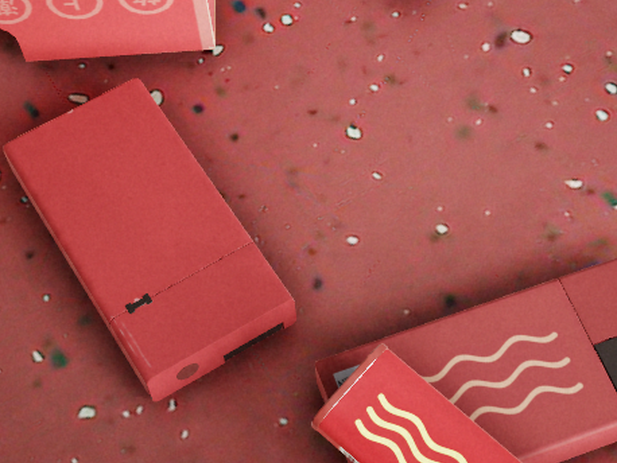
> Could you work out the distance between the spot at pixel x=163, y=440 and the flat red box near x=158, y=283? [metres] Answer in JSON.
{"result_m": 0.032}
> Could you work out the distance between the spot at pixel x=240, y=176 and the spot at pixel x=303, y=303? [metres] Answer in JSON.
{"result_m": 0.036}
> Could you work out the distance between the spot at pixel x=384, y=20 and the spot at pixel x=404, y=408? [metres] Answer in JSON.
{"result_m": 0.113}
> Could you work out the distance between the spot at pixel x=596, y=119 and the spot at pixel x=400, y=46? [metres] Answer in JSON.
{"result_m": 0.049}
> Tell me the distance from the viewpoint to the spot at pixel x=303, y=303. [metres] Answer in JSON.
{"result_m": 0.298}
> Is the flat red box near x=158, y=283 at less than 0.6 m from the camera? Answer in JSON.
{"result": true}
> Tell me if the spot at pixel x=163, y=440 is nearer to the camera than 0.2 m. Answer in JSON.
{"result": false}
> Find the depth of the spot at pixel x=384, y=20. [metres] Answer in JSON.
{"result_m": 0.336}
